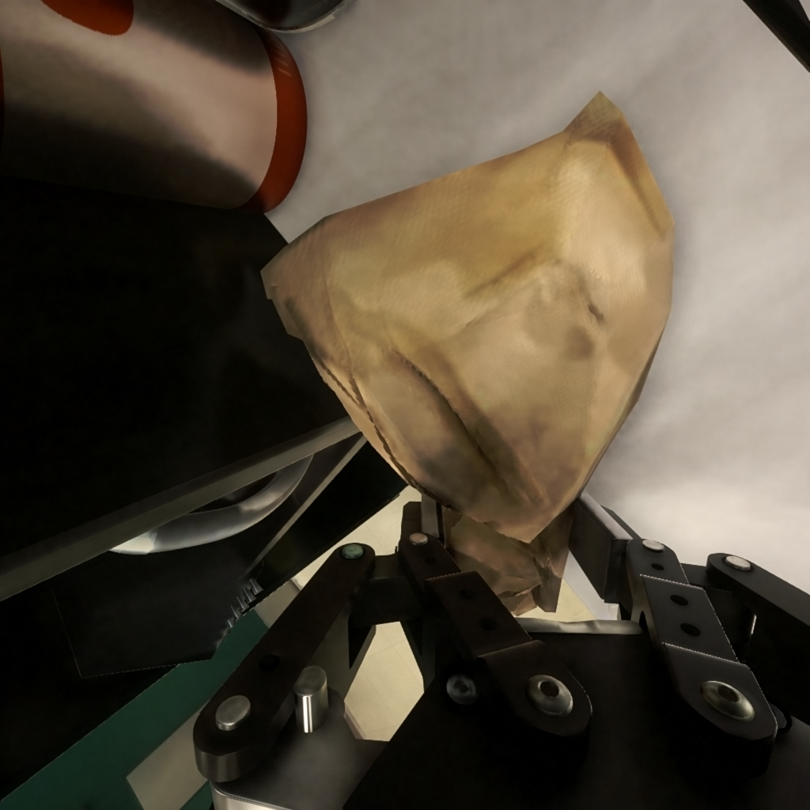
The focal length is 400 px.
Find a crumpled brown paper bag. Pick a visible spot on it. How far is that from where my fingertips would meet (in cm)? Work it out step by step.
Where the fingertips would meet: at (500, 509), depth: about 16.1 cm
Crumpled brown paper bag: at (481, 353), depth: about 11.1 cm
Ahead = object depth - fingertip depth = 11.1 - 16.1 = -5.0 cm
Right of the fingertips: about -1.7 cm
Down from the fingertips: about -5.6 cm
Distance = sqrt(ahead^2 + right^2 + down^2) = sqrt((-5.0)^2 + (-1.7)^2 + (-5.6)^2) = 7.7 cm
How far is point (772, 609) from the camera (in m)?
0.09
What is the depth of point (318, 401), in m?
0.19
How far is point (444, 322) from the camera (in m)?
0.11
